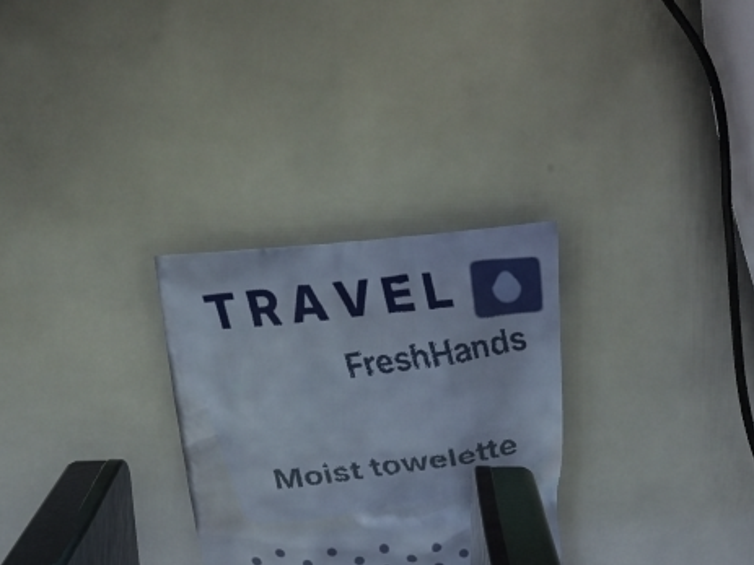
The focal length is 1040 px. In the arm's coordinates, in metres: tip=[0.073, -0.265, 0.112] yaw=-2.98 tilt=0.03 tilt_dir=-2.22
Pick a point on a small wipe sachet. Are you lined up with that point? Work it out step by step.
Small wipe sachet: pixel (372, 515)
Where the gripper would land: (317, 432)
Error right in the image ≈ 0.008 m
Error up in the image ≈ -0.013 m
Image right, in the arm's axes = (cos(yaw), sin(yaw)) = (cos(-2.98), sin(-2.98)) = (-0.987, -0.161)
Image up, in the arm's axes = (-sin(yaw), cos(yaw)) = (0.161, -0.987)
Move = error right * image right + error up * image up = 0.008 * (-0.987, -0.161) + (-0.013) * (0.161, -0.987) = (-0.010, 0.012) m
Target = tip + move = (0.073, -0.265) + (-0.010, 0.012) = (0.063, -0.253) m
Distance to move = sqrt((-0.010)^2 + 0.012^2) = 0.016 m
Lined up (within 0.02 m)? 0.016 < 0.02, so yes
